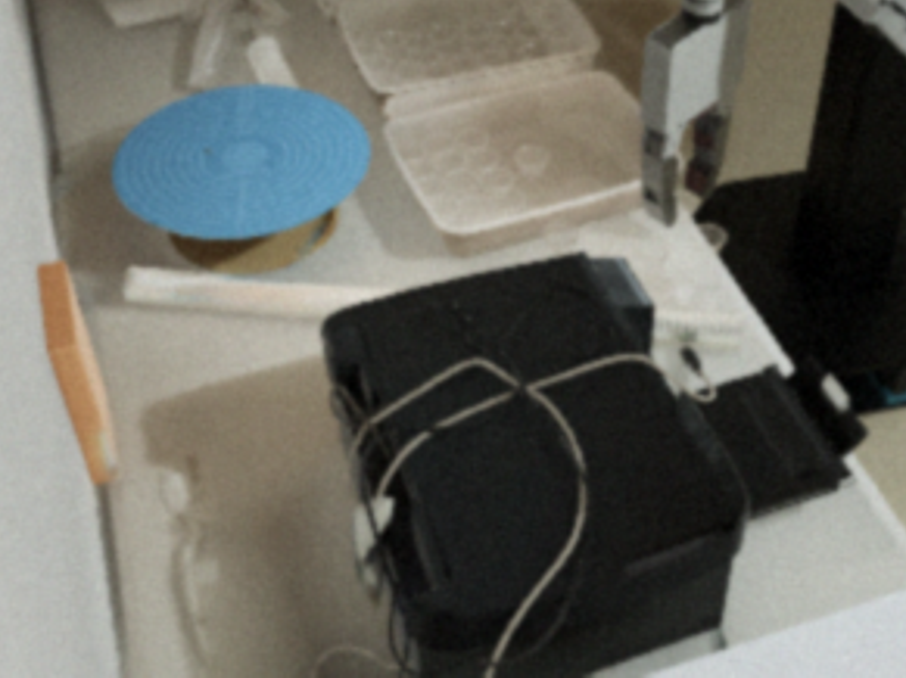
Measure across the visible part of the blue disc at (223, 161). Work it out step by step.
True span: about 30.2 cm
Edge pixels: (112, 161), (366, 161)
Span in pixels = 366 - 112 = 254 px
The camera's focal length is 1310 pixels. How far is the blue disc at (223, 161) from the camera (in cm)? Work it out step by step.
Depth = focal length * true span / span in pixels = 1310 * 30.2 / 254 = 155.8 cm
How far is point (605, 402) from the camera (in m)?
1.224
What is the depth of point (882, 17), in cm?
144.0
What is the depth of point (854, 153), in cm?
212.2
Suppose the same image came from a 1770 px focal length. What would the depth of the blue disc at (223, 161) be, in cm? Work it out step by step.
Depth = focal length * true span / span in pixels = 1770 * 30.2 / 254 = 210.4 cm
